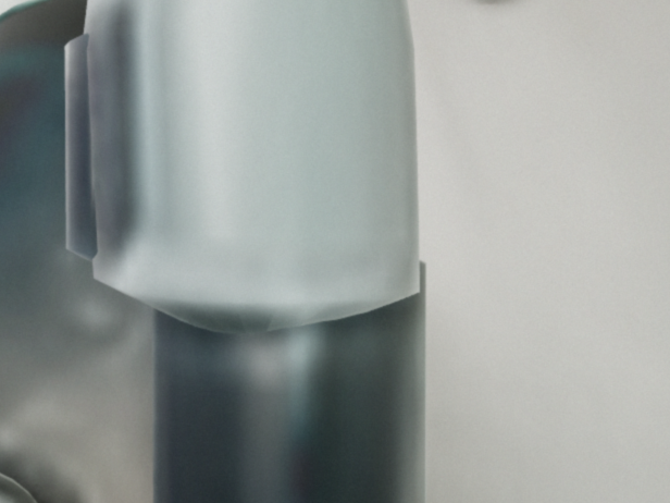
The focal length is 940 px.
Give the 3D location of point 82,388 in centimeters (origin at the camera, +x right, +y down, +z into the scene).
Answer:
(-3.7, 2.0, 13.5)

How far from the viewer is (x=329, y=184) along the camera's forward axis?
7.4cm

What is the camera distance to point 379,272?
7.7 cm

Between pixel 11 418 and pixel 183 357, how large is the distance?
58mm

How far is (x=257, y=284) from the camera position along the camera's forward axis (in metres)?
0.072

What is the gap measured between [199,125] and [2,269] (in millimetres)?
69

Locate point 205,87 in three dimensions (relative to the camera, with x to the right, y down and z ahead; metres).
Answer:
(-0.010, -0.012, 0.072)

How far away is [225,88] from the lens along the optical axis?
2.81 inches

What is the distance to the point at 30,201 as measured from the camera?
0.131 metres

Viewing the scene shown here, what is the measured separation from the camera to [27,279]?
0.430 feet

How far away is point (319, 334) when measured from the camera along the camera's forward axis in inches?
3.16

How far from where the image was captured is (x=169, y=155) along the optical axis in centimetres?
7.3

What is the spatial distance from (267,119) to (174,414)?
2.9 centimetres

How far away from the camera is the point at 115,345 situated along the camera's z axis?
13.8 centimetres

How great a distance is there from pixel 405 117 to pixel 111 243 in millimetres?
27

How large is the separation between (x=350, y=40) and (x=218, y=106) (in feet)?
0.040

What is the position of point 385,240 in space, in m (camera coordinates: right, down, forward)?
(0.004, -0.001, 0.077)
